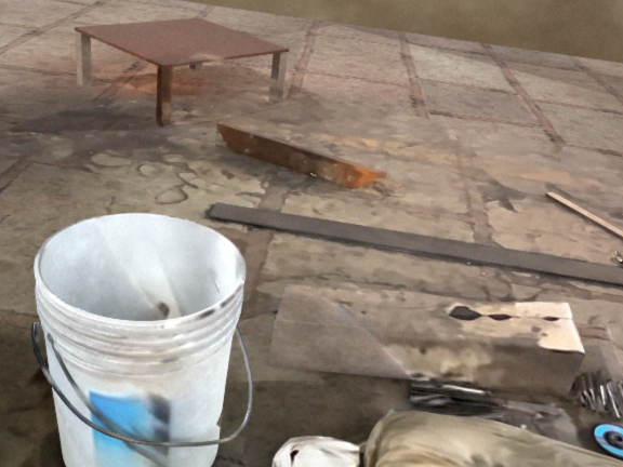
the white plastic bucket located at 161,350 to the wooden block located at 551,349 dist - 0.85m
nearer of the rusty steel bar located at 365,185 and the metal rod located at 476,403 - The metal rod
nearest to cam (the long flat metal bar located at 495,254|the white plastic bucket located at 161,350) - The white plastic bucket
